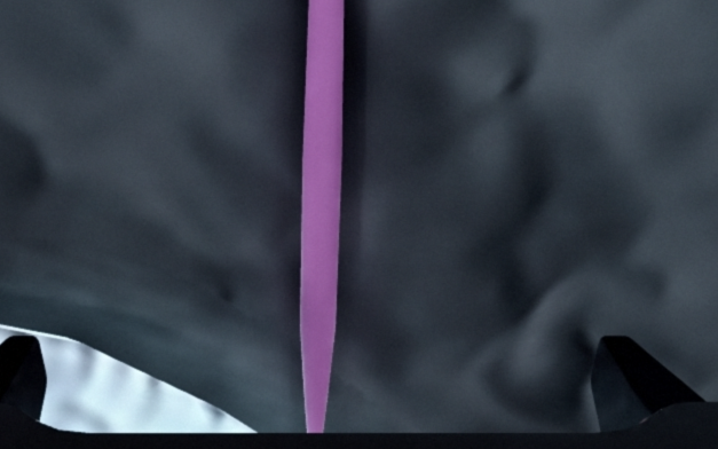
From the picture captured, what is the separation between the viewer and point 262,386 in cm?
20.7

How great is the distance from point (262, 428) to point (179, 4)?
0.110m

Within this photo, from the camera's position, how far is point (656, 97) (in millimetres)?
166

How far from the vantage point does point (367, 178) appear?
173mm

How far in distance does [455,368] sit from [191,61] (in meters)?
0.093

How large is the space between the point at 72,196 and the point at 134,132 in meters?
0.021

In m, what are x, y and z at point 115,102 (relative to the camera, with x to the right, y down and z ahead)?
(-0.046, -0.023, 0.162)

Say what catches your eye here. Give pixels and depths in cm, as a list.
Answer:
- pink applicator pen (326, 204): 16.3 cm

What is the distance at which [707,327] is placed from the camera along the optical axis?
19.5 cm

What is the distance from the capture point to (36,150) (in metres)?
0.168

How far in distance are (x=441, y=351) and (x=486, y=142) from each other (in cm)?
5.3

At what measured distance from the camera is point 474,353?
19.9 cm

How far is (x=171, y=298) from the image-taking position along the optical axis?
192 mm

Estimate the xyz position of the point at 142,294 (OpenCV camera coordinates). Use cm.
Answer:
(-4.8, 1.5, 19.1)

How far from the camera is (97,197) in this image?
175 mm
